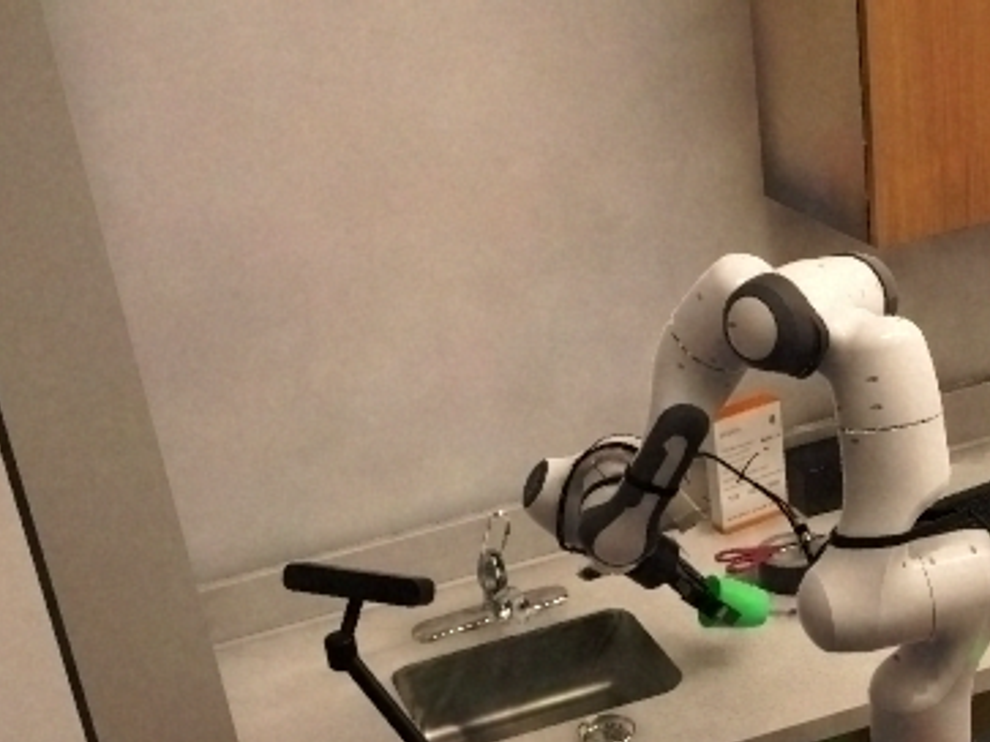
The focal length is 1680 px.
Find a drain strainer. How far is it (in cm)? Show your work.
Position in the image: (595, 726)
Opposite edges: (578, 733), (635, 733)
Apparent size = 635 - 578 = 57 px
Real size: about 7.5 cm
Depth = focal length * real size / apparent size = 1680 * 7.5 / 57 = 221.1 cm
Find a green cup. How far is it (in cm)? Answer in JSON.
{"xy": [735, 598], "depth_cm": 227.1}
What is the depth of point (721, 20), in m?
2.46
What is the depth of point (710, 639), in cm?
239.9
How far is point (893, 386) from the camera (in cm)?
174.1
